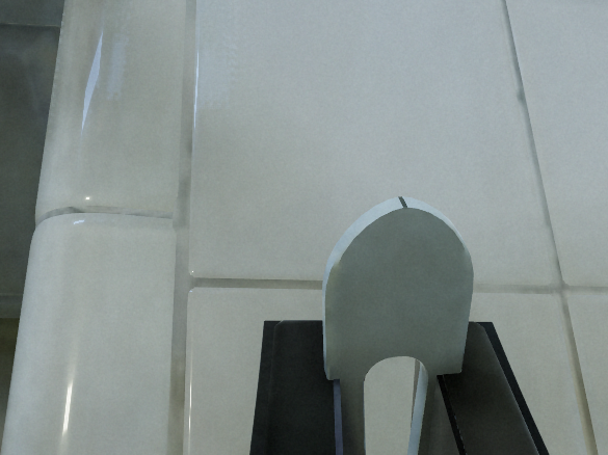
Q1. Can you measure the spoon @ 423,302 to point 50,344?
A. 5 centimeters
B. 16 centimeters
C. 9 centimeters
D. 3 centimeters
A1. B

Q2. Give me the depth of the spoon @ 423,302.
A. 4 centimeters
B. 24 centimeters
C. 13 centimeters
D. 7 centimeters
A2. D

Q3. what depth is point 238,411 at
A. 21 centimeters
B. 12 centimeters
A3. A

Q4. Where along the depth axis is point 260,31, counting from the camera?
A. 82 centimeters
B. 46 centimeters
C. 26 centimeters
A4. C

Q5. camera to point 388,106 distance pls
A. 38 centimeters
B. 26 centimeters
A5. B

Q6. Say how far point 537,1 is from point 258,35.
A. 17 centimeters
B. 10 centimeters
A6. B

